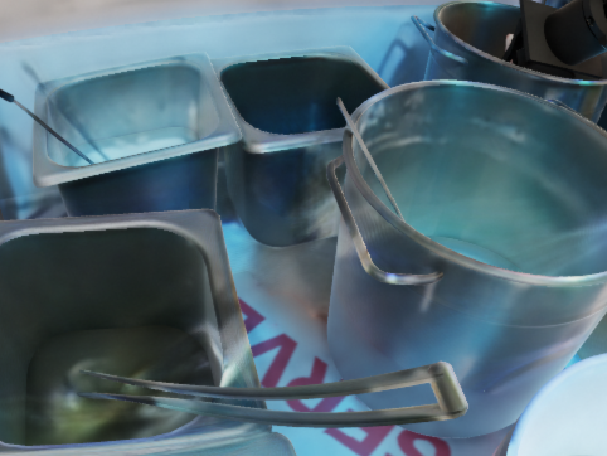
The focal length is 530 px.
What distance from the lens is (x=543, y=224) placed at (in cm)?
42.9

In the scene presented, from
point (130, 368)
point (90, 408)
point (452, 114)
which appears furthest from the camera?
point (452, 114)

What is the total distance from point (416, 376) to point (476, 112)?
28.0 cm

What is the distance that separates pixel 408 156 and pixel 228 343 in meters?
0.23

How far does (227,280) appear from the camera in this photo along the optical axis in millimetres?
298

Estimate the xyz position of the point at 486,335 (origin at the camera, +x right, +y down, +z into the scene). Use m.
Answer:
(0.099, 0.061, 0.274)

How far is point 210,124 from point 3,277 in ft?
0.74

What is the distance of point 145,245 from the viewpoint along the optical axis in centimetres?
33.4

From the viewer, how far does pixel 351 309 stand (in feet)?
1.14

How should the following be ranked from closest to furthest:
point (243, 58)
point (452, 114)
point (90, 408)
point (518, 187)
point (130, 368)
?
point (90, 408) < point (130, 368) < point (452, 114) < point (518, 187) < point (243, 58)

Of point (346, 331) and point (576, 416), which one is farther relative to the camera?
point (346, 331)

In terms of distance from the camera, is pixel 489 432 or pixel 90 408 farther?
pixel 489 432

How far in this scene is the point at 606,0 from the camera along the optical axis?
37.9cm

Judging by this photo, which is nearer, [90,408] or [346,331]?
[90,408]

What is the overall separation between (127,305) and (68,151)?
0.20 meters

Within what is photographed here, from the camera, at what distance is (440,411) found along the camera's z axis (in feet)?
0.60

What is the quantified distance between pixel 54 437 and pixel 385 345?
0.740 ft

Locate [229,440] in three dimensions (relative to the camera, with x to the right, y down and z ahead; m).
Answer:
(-0.035, 0.095, 0.223)

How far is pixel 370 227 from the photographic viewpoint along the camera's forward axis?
0.29 meters

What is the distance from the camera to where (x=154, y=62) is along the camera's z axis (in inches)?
18.94

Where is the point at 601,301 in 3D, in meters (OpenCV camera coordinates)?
(0.165, 0.046, 0.263)

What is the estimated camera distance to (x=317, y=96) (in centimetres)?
56.5

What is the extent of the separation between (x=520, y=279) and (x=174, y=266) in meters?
0.22
